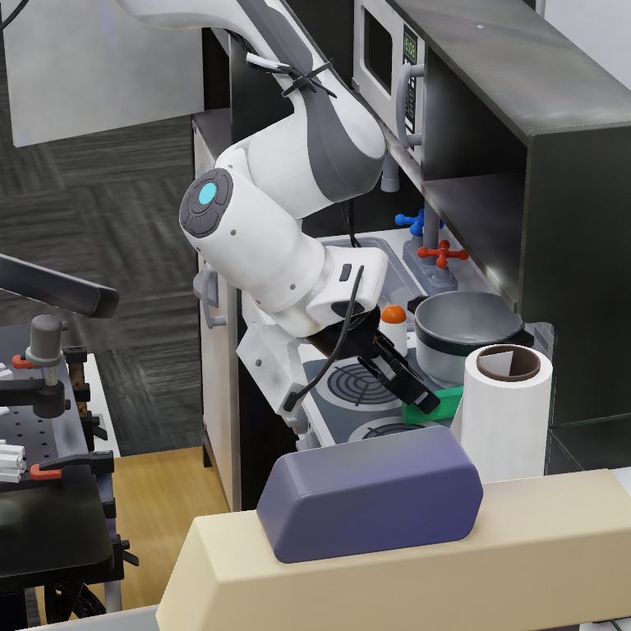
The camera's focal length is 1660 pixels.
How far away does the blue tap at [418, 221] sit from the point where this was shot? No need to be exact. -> 7ft
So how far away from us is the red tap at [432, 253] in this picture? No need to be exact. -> 7ft
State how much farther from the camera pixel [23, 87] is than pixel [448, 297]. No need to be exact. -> 1ft
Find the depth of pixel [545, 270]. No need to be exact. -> 5ft
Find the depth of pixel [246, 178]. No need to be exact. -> 5ft
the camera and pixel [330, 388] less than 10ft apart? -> Yes
